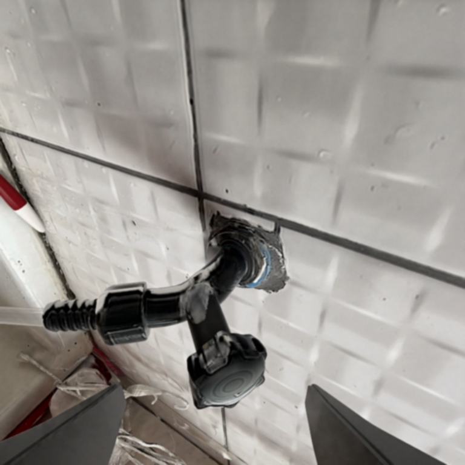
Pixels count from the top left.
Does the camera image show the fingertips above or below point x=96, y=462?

The fingertips appear above point x=96, y=462 in the camera image.

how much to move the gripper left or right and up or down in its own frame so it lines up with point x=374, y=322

The sideways and vertical offset from the gripper's axis to point x=374, y=322 is 7.6 centimetres to the right and 1.3 centimetres down.

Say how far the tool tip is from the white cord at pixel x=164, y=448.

That's about 26.7 centimetres.

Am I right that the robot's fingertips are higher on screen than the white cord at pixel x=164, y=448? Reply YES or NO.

YES.

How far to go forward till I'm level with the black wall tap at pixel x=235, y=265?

The black wall tap at pixel x=235, y=265 is 6.2 centimetres ahead.

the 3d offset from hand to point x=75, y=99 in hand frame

Point x=75, y=99 is 9.0 centimetres to the left, 7.3 centimetres up and 14.3 centimetres forward.

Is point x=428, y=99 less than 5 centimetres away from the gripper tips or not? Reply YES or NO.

NO.

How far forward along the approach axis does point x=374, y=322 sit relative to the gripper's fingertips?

4.5 centimetres along the approach axis.

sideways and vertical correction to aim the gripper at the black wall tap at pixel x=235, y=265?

0.7 centimetres to the right and 0.9 centimetres up to line up with the black wall tap at pixel x=235, y=265.

